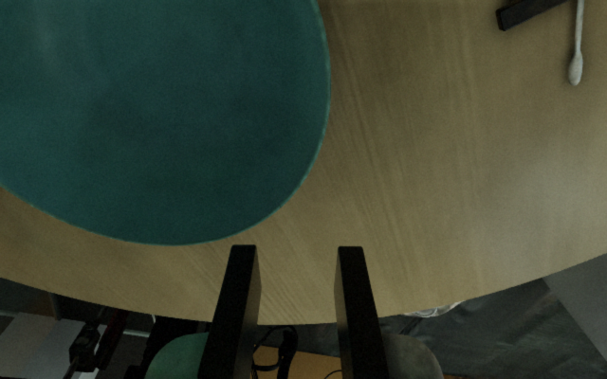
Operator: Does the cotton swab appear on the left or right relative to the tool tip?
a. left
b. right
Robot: b
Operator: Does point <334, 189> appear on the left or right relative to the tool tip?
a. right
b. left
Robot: a
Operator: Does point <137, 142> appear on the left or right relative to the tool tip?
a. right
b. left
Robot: b
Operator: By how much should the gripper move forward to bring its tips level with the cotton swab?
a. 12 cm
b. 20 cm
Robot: a
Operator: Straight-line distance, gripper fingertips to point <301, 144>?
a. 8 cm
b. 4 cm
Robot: a
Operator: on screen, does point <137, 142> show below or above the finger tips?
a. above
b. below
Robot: a
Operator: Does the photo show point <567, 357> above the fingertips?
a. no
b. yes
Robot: a
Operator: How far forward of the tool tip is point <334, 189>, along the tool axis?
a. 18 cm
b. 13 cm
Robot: b
